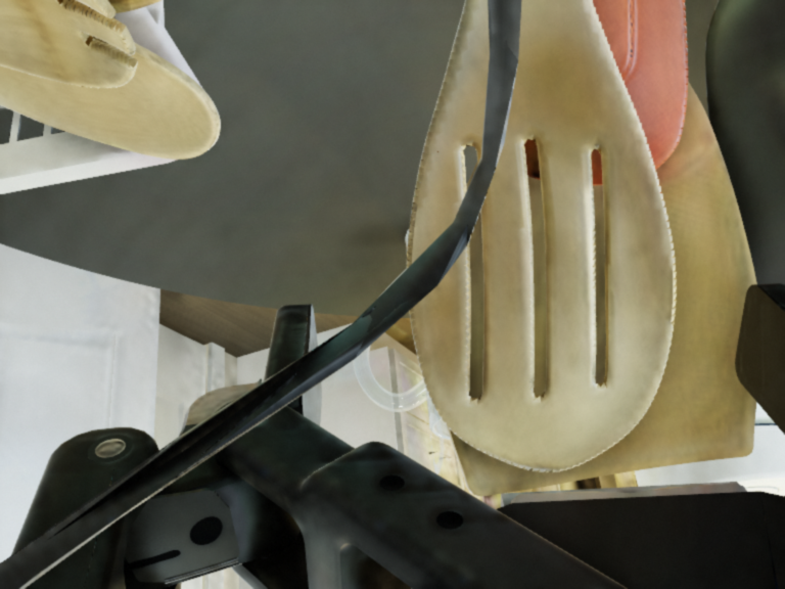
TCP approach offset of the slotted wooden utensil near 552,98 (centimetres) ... 1.6
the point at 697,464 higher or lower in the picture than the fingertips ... lower
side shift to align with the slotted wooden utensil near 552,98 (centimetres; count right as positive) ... +0.8
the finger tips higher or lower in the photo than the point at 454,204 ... lower
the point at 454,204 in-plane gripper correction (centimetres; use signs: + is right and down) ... (-1.3, -2.1)
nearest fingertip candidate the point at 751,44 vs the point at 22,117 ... point at 751,44
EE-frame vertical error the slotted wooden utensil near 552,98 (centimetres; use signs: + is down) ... -4.3
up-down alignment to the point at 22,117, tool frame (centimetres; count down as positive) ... +1.7
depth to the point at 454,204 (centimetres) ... 17.3
